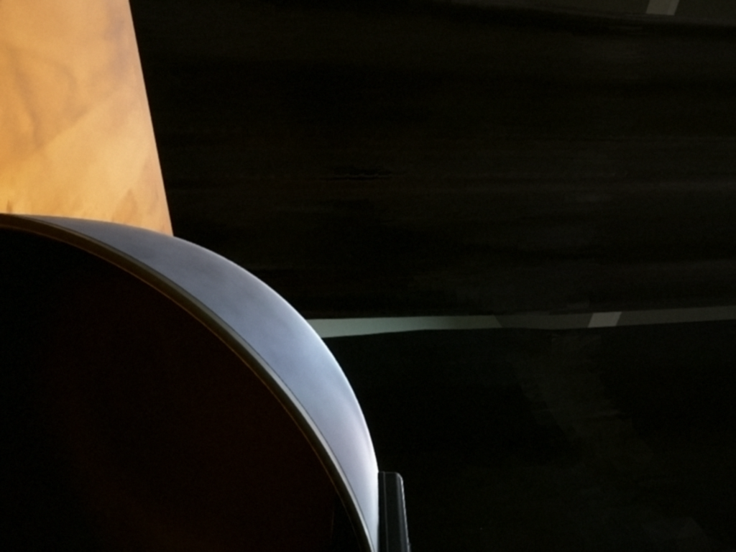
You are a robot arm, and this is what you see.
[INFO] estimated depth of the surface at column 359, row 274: 70.9 cm.
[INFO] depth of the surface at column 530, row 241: 74.0 cm.
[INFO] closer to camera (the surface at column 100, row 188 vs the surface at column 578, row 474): The surface at column 100, row 188.
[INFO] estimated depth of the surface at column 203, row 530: 18.7 cm.
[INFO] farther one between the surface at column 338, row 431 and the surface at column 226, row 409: The surface at column 226, row 409.
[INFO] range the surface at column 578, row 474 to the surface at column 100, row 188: 63.8 cm.
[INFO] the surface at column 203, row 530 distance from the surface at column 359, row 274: 53.4 cm.
